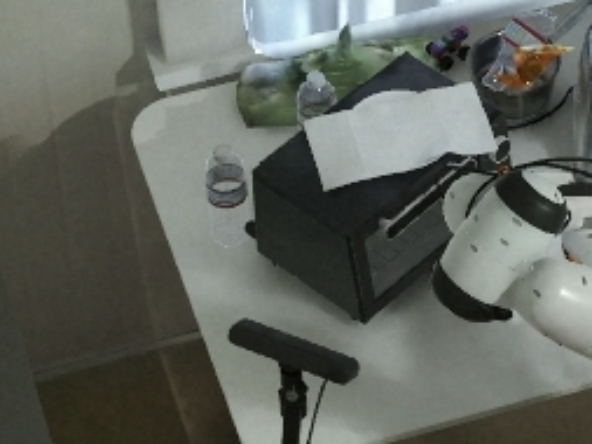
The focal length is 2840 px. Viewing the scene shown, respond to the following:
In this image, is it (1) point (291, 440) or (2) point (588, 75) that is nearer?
(1) point (291, 440)

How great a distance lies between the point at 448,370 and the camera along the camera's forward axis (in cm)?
432.1

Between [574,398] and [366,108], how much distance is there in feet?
3.447

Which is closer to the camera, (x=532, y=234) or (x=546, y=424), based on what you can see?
(x=532, y=234)

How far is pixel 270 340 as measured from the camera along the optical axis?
360.8 cm

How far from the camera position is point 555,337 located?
12.136 feet

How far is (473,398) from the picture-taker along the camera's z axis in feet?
14.050

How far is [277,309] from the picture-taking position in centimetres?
441.9

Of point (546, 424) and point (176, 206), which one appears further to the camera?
point (546, 424)

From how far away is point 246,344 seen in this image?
3.622m

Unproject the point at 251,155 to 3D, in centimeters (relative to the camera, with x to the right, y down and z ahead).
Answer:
(-7.3, -10.9, 464.4)

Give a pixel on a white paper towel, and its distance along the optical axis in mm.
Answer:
[408, 129], 4362 mm

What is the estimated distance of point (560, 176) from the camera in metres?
4.203

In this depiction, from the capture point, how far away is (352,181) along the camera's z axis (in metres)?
4.295

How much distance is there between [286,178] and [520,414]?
1064 mm

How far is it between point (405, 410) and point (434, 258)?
27.7 centimetres

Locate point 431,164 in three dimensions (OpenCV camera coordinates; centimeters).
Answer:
(20.7, -8.8, 432.7)

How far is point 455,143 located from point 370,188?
150 mm
